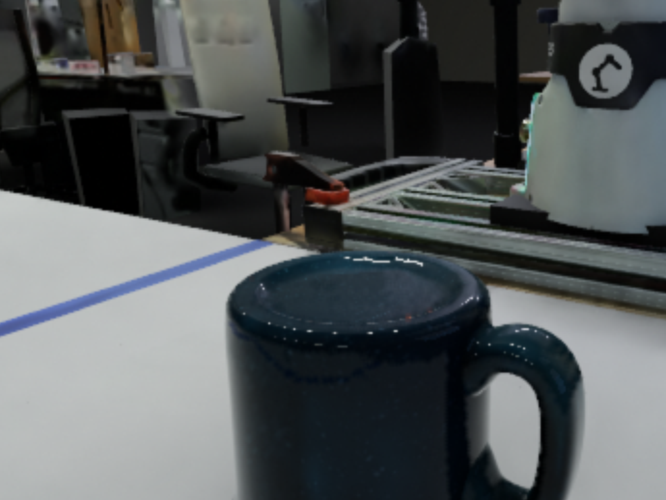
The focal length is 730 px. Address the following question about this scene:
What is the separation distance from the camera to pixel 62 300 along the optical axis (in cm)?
54.3

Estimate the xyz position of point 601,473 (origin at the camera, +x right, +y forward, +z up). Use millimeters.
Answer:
(114, 302, -95)

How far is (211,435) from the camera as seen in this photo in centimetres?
35.3

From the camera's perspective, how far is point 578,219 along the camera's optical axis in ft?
1.643

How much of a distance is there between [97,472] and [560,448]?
8.01 inches

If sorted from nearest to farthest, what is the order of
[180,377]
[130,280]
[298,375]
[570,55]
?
[298,375], [180,377], [570,55], [130,280]

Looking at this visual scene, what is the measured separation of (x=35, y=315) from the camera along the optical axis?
1.690ft

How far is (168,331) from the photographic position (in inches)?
18.83

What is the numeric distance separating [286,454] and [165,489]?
0.099m

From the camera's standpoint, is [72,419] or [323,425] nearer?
[323,425]

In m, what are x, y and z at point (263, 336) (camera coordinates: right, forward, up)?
(-0.021, 0.233, -0.027)

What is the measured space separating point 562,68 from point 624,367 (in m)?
0.220

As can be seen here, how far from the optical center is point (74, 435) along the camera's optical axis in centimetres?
36.1

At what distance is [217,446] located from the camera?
1.125 ft

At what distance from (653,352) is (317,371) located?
26.8cm

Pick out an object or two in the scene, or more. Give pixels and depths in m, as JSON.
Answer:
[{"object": "dark teal mug", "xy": [371, 464], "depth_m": 0.231}]

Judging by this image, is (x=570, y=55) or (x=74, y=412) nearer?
(x=74, y=412)

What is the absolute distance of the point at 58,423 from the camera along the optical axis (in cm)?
37.2
